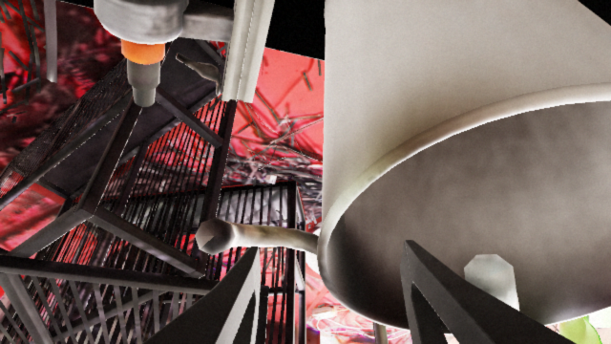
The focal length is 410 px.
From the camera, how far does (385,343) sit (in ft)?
3.799

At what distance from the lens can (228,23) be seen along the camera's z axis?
0.254 meters

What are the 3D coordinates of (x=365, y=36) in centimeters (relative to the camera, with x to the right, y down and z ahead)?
(2.4, -5.5, 16.5)

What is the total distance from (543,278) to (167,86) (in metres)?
0.872

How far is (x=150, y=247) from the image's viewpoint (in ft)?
1.650

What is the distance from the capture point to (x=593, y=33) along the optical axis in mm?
118

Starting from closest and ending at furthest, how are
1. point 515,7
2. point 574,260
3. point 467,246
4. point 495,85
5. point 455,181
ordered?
point 495,85 < point 515,7 < point 574,260 < point 467,246 < point 455,181

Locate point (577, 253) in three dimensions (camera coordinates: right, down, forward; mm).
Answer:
(125, 38, 187)

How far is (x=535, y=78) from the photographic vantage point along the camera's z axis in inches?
4.01

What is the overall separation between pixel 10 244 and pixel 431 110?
1646mm

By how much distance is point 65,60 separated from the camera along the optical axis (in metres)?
0.871

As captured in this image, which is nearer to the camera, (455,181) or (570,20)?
(570,20)

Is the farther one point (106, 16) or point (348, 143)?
point (106, 16)

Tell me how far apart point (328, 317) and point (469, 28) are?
1722 millimetres

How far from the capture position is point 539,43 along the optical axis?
0.113 m

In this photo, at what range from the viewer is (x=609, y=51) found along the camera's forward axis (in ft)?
0.362

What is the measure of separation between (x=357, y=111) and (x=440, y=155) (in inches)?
5.58

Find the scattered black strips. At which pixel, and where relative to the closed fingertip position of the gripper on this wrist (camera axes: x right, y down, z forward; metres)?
(311, 187), offset (0.009, 0.015, 1.016)
